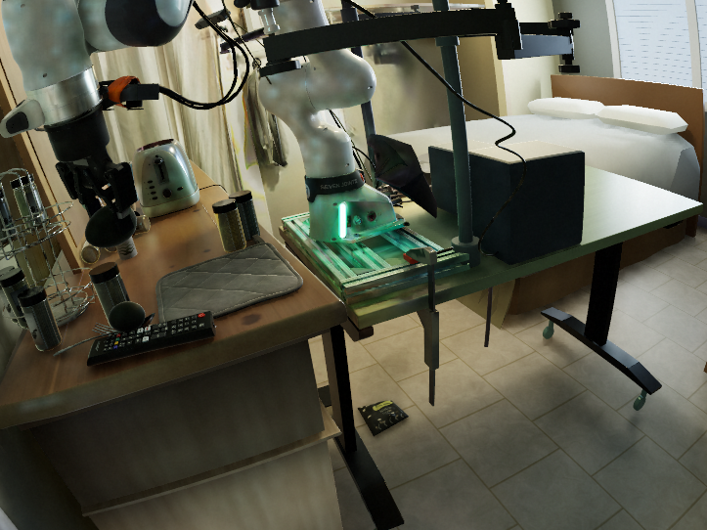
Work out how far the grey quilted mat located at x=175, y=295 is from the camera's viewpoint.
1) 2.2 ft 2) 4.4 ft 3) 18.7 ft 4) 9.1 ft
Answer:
1)
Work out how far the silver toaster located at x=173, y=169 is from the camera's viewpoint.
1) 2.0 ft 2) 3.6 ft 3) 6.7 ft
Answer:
2)
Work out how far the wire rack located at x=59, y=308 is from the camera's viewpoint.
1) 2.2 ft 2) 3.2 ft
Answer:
1)
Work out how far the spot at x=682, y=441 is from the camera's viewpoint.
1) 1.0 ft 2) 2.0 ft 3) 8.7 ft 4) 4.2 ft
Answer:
4)
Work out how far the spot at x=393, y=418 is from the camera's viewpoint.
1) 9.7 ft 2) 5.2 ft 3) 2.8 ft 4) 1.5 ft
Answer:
2)
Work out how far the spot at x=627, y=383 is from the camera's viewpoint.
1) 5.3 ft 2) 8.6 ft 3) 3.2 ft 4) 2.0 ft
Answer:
1)
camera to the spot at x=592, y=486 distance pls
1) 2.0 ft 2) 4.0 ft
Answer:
2)
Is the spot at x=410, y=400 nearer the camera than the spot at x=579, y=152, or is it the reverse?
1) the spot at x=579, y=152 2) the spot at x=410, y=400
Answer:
1)
